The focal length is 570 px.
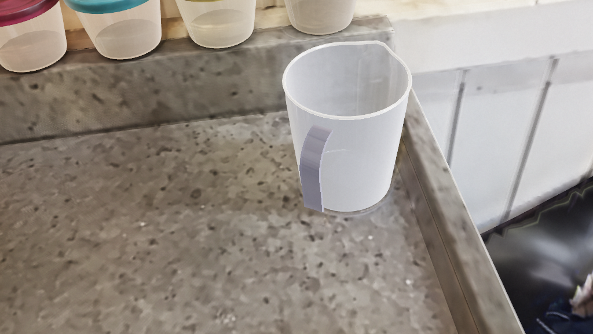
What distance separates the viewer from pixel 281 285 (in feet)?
1.329

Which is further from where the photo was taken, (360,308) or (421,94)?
(421,94)

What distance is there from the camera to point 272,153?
502mm

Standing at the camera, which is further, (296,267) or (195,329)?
(296,267)

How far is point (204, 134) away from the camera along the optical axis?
0.526m

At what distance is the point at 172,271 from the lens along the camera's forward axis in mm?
418

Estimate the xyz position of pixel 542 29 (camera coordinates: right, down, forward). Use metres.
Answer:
(0.239, -0.133, 0.554)

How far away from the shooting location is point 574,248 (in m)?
0.783

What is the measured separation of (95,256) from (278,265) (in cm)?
13.9

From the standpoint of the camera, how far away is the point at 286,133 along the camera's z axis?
1.707ft

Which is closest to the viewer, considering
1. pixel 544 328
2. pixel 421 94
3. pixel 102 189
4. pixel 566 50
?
pixel 102 189

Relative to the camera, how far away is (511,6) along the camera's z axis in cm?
53.2

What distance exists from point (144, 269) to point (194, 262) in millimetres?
37

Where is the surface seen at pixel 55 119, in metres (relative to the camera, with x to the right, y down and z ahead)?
(-0.218, -0.043, 0.517)

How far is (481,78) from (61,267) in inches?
18.42

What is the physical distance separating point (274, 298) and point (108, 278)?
12.4 centimetres

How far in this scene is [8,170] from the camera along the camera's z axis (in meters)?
0.505
